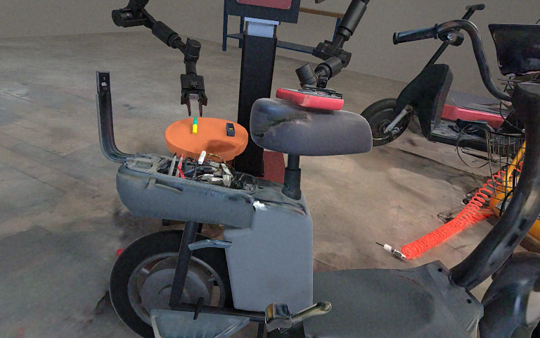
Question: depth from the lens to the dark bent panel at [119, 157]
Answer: 70.6 centimetres.

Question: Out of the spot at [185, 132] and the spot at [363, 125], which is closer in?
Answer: Looks like the spot at [363, 125].

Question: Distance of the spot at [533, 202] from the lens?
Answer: 72.1 centimetres, roughly.

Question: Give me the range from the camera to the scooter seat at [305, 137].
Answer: 57.1 centimetres from the camera.

